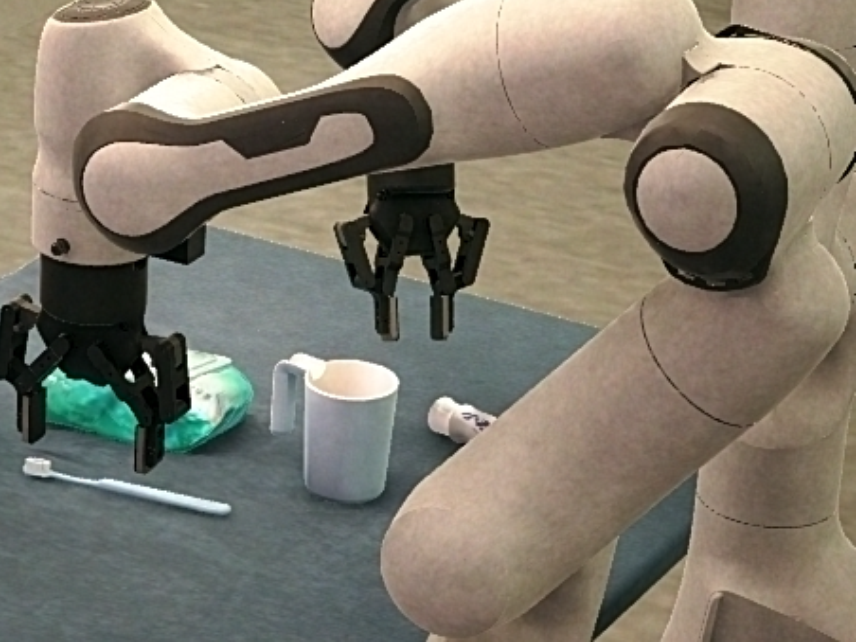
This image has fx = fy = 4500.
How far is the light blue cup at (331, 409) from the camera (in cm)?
388.0
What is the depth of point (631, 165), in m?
2.79
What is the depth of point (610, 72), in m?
2.83
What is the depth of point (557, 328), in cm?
415.0
